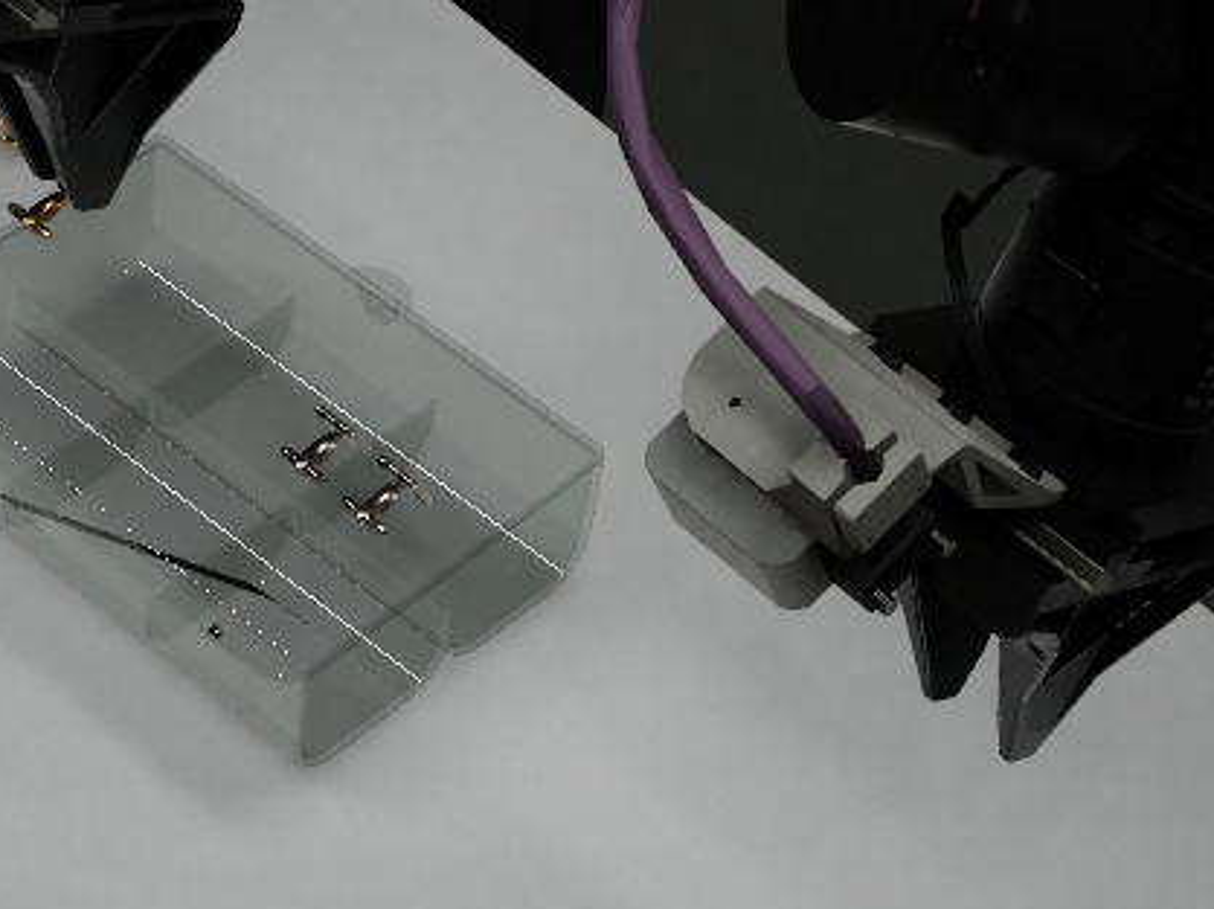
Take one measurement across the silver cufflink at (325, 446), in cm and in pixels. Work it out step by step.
True size ≈ 1.9 cm
Edges: (299, 473), (348, 424)
Size in pixels = √((348 − 299)² + (473 − 424)²) = 69 px
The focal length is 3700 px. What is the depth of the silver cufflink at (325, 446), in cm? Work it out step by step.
Distance from the camera = focal length × true size ÷ size in pixels = 3700 × 1.9 ÷ 69 = 101.9 cm
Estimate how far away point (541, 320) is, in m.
1.143
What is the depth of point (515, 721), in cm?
103.3
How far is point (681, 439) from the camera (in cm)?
75.1
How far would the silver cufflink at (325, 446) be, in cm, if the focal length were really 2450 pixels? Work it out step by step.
Distance from the camera = focal length × true size ÷ size in pixels = 2450 × 1.9 ÷ 69 = 67.5 cm
